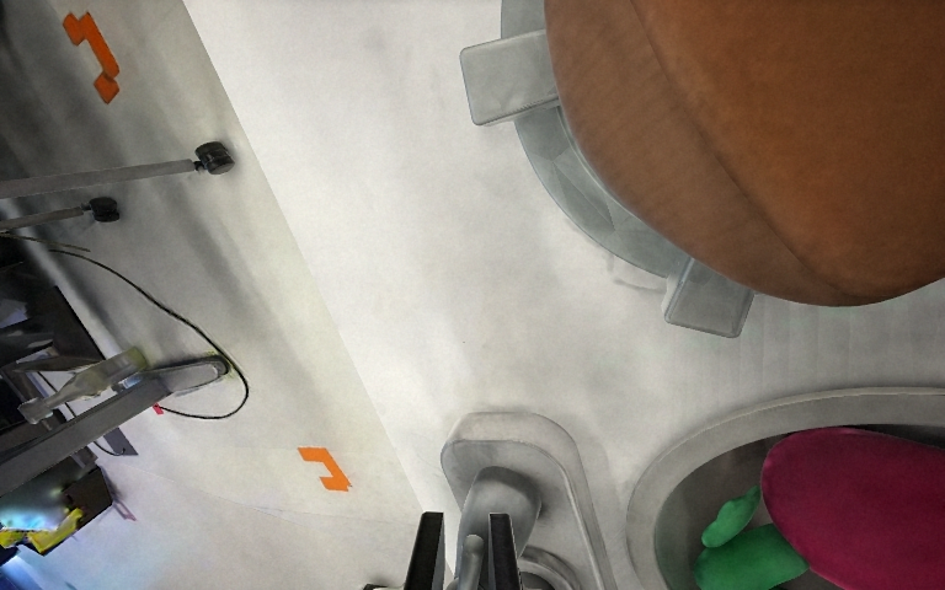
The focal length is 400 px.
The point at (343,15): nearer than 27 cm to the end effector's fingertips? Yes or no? yes
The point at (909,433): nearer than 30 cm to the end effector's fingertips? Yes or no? yes
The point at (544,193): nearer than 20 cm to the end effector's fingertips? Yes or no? yes
